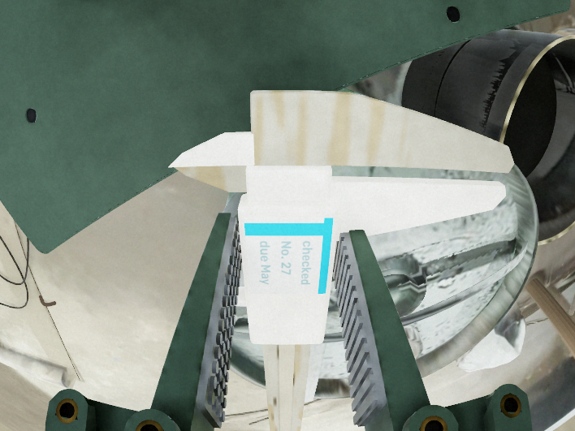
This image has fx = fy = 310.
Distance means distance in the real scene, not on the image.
straight-line distance the spot at pixel (57, 96) to the spot at pixel (376, 295): 22.7 centimeters.
the spot at pixel (313, 324) depth from viewpoint: 11.9 centimeters.
the spot at pixel (477, 28) distance to camera: 15.5 centimeters.
depth of the spot at pixel (57, 96): 15.9 centimeters.
more remote of the spot at pixel (498, 305) and the spot at pixel (322, 312): The spot at pixel (498, 305).
farther target (the spot at pixel (376, 295), the spot at pixel (488, 8)): The spot at pixel (488, 8).
d(the spot at pixel (322, 312), the spot at pixel (488, 8)): 22.6 centimeters.
